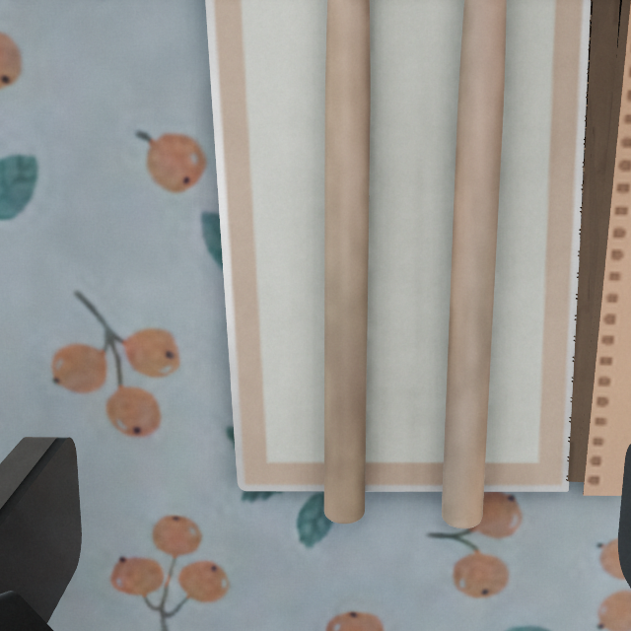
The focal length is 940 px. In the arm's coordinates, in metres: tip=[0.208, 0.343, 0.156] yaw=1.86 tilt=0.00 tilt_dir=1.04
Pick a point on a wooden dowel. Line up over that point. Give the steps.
Wooden dowel: at (339, 358)
Going straight down, the gripper lands at: (343, 253)
Error right in the picture ~ -0.002 m
Error up in the picture ~ -0.040 m
Picture right, in the arm's axes = (cos(yaw), sin(yaw)) = (cos(1.86), sin(1.86)) = (-0.285, 0.958)
Picture up, in the arm's axes = (-sin(yaw), cos(yaw)) = (-0.958, -0.285)
Move = error right * picture right + error up * picture up = -0.002 * (-0.285, 0.958) + (-0.040) * (-0.958, -0.285) = (0.039, 0.009) m
Goal = tip + move = (0.208, 0.343) + (0.039, 0.009) = (0.247, 0.352) m
Length of the move = sqrt(0.039**2 + 0.009**2) = 0.040 m
Lined up to begin with (within 0.02 m)? 0.040 >= 0.02, so no
